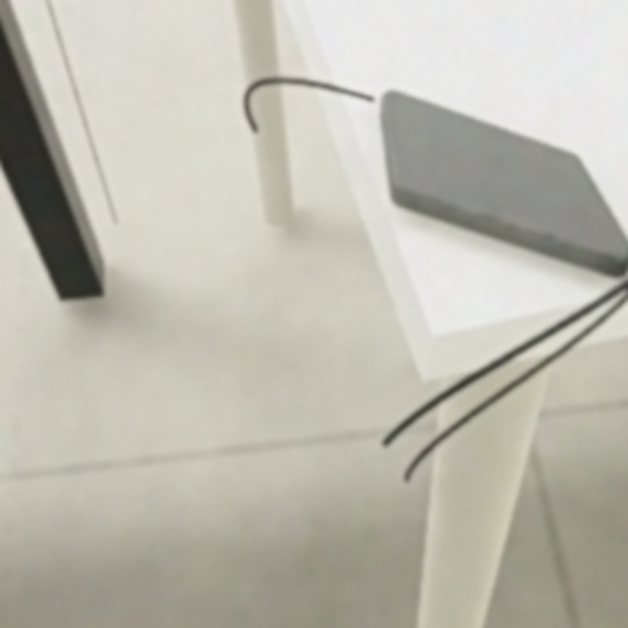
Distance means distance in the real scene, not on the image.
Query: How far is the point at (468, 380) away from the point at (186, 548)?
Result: Around 76.1 centimetres.
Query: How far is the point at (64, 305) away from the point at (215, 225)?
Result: Around 18.9 centimetres.
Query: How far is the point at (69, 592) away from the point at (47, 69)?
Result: Around 68.4 centimetres.
